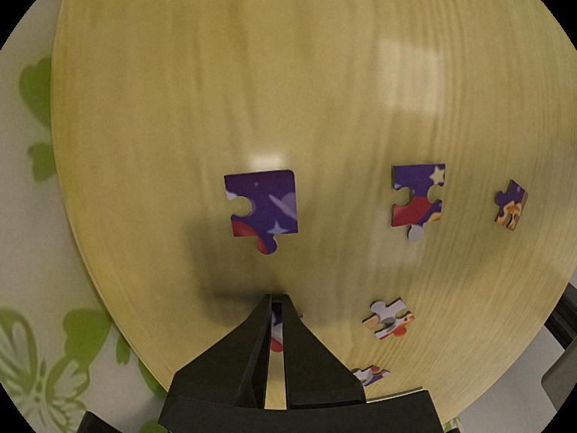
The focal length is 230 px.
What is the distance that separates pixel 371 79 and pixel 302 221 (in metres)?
0.07

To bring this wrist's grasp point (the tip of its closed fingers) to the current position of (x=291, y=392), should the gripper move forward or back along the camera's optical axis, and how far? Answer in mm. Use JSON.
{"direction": "back", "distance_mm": 77}

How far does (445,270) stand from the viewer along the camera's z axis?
12.0 centimetres

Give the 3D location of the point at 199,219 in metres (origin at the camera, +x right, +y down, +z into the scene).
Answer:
(-0.043, 0.001, 0.105)

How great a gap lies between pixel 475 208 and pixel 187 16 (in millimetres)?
181

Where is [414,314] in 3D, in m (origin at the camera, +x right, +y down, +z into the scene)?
(0.088, 0.069, 0.134)

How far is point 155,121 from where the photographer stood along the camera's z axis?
86 millimetres

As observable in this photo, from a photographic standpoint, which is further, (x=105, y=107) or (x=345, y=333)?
(x=345, y=333)

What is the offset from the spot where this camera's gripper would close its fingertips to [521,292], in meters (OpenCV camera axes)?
(0.246, 0.031, 0.017)

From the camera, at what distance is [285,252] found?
0.11m

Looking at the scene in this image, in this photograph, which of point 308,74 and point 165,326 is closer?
point 308,74

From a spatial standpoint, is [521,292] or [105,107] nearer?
[105,107]

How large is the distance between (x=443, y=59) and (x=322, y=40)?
61 millimetres

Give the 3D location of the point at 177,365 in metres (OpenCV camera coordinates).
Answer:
(-0.100, 0.134, 0.159)

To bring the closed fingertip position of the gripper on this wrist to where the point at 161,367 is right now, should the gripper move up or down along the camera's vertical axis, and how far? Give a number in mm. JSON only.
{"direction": "down", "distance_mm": 99}

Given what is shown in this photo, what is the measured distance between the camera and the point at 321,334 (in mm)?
137

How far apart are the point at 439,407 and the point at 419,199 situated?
45.3cm

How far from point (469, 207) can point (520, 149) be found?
0.06 metres

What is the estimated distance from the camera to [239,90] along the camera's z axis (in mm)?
83

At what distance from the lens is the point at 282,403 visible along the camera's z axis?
18.5cm

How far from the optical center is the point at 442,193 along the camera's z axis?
0.10 meters

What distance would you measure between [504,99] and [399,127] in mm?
82

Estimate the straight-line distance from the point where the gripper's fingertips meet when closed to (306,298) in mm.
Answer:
17

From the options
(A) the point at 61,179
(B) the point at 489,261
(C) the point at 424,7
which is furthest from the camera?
(B) the point at 489,261

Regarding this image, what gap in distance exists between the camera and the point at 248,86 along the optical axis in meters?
0.08

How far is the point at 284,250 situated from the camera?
11.1cm

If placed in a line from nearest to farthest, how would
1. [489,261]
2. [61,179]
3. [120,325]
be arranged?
[61,179], [489,261], [120,325]
